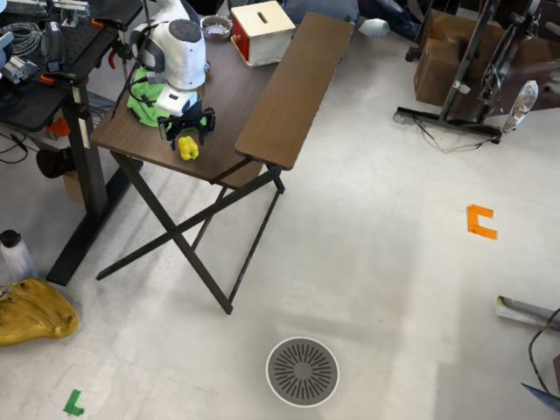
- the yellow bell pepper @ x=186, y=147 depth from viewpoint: 1.51 m
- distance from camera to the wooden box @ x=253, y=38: 1.73 m
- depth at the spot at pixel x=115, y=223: 2.25 m
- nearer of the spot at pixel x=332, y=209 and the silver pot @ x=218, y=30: The silver pot @ x=218, y=30
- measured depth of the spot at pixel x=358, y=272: 2.23 m
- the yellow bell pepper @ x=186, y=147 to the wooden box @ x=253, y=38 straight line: 0.43 m
